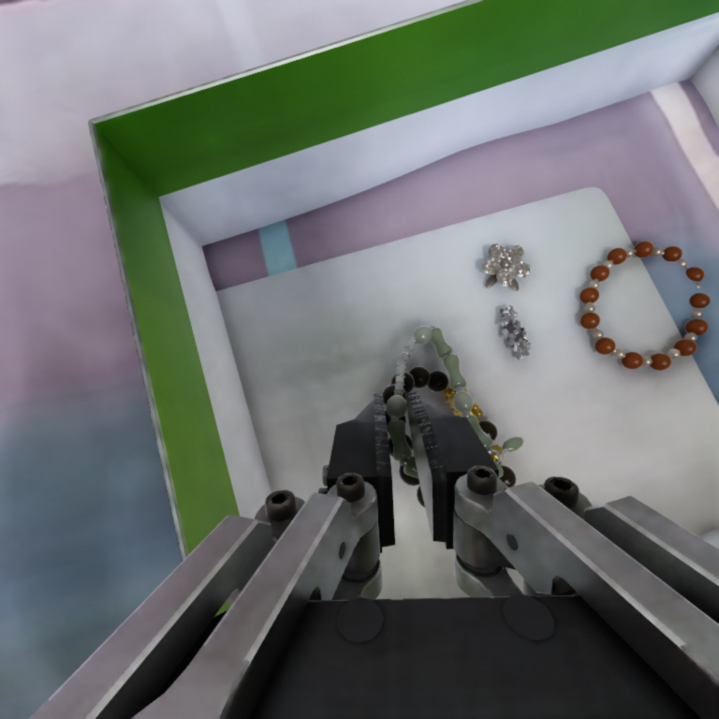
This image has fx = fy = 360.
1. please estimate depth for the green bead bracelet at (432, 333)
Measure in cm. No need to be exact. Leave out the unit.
15
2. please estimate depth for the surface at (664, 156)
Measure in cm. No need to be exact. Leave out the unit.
18
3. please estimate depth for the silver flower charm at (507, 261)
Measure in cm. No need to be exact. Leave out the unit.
16
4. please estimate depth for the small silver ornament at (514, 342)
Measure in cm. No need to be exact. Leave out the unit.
16
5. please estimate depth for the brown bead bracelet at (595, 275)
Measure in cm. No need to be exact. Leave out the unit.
16
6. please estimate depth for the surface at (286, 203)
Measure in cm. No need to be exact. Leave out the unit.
17
